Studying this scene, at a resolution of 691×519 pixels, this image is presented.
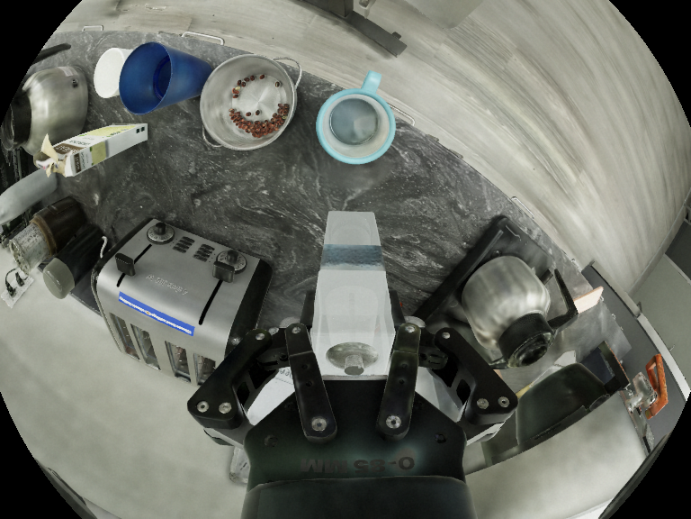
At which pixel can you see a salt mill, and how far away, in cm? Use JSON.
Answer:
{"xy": [345, 277], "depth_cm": 16.9}

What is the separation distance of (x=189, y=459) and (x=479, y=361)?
1.815ft

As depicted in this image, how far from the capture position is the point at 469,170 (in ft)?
1.125

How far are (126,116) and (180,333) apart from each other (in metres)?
0.372

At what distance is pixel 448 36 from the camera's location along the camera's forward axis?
2.558ft

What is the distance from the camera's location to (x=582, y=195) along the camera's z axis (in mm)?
1183

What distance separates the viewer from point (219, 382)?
0.298ft

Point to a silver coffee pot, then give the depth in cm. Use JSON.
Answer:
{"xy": [496, 287], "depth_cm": 37.4}

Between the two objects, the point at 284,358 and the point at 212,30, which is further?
the point at 212,30

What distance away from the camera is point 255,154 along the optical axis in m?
0.332

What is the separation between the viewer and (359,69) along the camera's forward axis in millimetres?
908

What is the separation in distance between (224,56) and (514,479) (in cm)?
64.5

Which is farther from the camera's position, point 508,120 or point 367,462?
point 508,120

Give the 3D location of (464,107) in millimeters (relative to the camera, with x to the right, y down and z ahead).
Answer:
(574, -730, 983)

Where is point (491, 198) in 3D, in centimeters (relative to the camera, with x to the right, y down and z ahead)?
(24.3, -10.1, 36.8)

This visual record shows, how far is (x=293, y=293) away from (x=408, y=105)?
3.301ft

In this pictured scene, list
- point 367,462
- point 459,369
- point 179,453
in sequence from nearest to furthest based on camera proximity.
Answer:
point 367,462, point 459,369, point 179,453

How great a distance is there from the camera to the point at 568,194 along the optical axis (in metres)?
1.193

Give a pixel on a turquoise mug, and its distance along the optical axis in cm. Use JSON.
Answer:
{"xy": [345, 135], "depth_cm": 31.1}

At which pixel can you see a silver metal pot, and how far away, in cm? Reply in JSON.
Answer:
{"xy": [221, 102], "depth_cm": 27.5}

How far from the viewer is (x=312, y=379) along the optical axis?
9.2 cm

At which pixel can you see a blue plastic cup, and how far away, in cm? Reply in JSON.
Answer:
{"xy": [144, 70], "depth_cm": 17.7}
